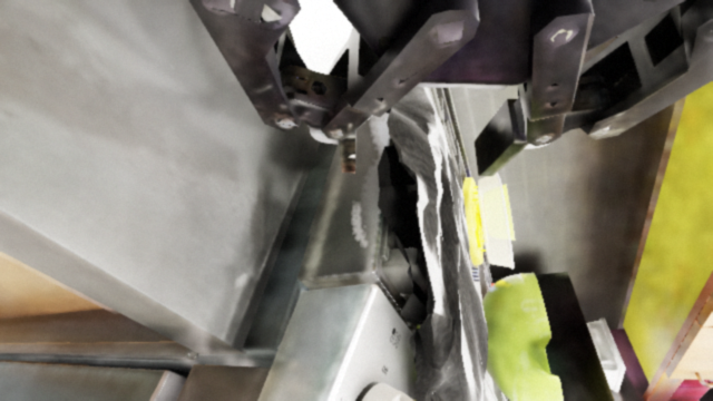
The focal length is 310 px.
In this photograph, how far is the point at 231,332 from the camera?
0.579ft

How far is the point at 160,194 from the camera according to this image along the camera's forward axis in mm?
155

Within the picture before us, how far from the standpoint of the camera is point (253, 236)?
0.207 metres

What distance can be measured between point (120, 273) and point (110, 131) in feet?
0.206

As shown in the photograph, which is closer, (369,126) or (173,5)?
(173,5)

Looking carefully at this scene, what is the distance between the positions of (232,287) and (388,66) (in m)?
0.157

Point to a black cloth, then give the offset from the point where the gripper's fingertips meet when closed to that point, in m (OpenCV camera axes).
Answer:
(445, 244), offset (0.035, 0.054, 0.062)

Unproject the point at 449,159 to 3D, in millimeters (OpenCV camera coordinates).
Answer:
(116, -51, 386)

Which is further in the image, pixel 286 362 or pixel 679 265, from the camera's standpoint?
pixel 679 265

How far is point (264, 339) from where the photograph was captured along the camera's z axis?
179 millimetres

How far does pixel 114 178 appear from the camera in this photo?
137 mm

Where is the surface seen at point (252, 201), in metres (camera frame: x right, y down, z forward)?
(-0.071, 0.000, 0.213)

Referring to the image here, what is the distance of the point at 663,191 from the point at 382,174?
0.927 meters

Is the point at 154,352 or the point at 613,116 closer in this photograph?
the point at 613,116

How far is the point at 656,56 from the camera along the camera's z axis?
9.5 centimetres

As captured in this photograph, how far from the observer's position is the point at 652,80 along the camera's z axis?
0.094 m

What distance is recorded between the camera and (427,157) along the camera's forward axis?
8.94 inches

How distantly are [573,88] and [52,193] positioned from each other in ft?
0.586

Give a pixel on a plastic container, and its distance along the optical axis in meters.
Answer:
(497,255), 0.534 meters
